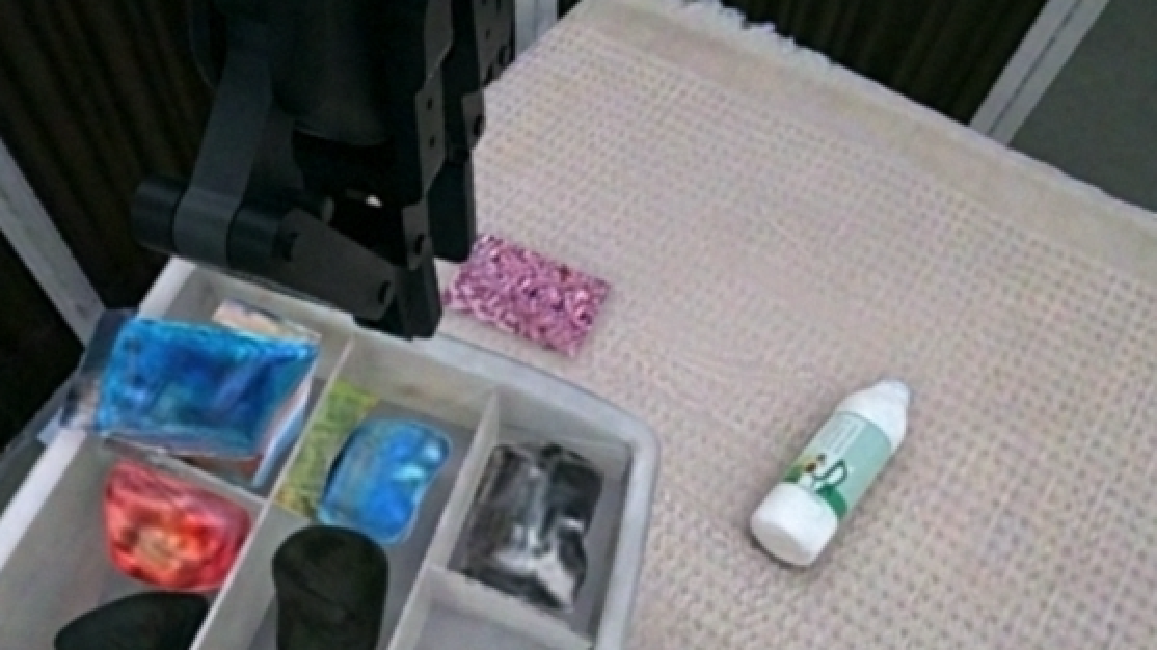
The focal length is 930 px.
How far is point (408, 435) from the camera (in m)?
0.267
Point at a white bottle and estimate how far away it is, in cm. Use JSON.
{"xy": [838, 480], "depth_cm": 46.3}
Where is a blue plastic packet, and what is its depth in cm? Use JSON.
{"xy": [244, 424], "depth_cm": 25.2}
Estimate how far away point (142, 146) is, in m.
0.873
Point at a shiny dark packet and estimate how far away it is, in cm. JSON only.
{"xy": [526, 545], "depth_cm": 27.0}
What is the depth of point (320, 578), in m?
0.221
